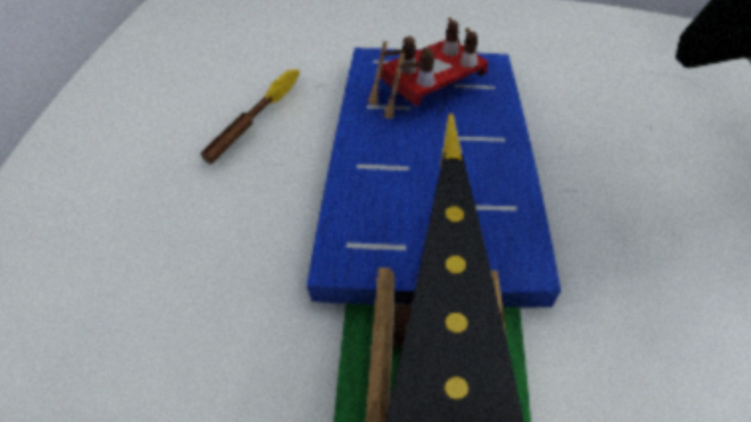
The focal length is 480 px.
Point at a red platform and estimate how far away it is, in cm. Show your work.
Position in the image: (417, 76)
Opposite edges: (372, 87), (477, 37)
Size in pixels = √((477 - 372)² + (87 - 37)²) = 116 px
Actual size ≈ 7.6 cm
Depth = focal length · actual size / size in pixels = 480 · 7.6 / 116 = 31.4 cm
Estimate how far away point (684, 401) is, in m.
0.188
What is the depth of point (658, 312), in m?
0.227
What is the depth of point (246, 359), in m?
0.206
